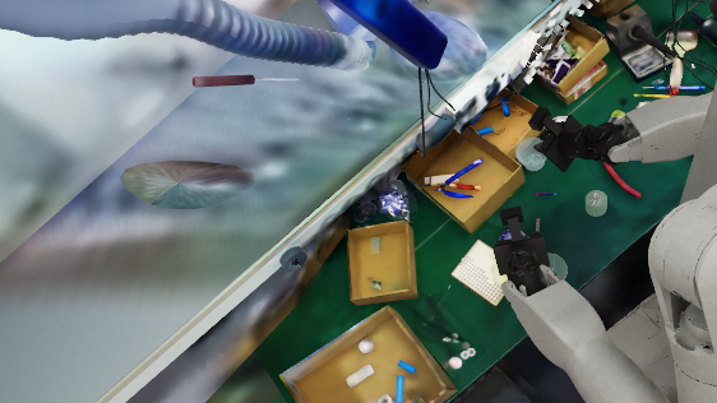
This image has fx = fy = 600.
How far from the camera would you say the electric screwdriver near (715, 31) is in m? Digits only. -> 1.43
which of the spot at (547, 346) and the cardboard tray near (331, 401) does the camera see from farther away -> cardboard tray near (331, 401)
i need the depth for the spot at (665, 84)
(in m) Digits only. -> 1.46
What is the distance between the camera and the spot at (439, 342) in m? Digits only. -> 1.38
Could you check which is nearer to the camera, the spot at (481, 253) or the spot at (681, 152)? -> spot at (681, 152)
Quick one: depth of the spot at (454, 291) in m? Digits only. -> 1.42
